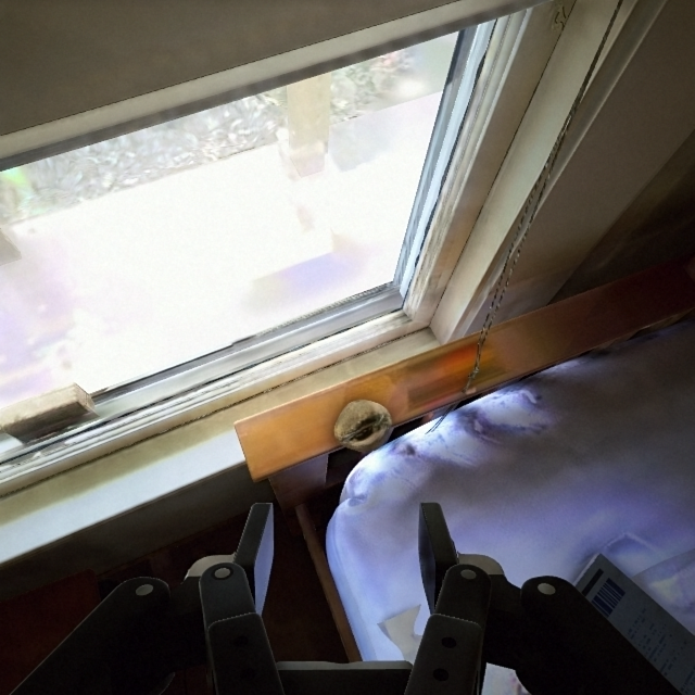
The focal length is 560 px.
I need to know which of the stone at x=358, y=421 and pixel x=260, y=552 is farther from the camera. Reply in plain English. The stone at x=358, y=421 is the farther one.
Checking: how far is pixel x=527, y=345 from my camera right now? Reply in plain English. Somewhere near 63.3 cm.
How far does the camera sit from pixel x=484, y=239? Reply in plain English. 62.8 cm from the camera.
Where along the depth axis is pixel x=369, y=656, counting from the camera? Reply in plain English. Pixel x=369, y=656 sits about 72.5 cm away.
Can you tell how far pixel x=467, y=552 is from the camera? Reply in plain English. It's 65.3 cm away.
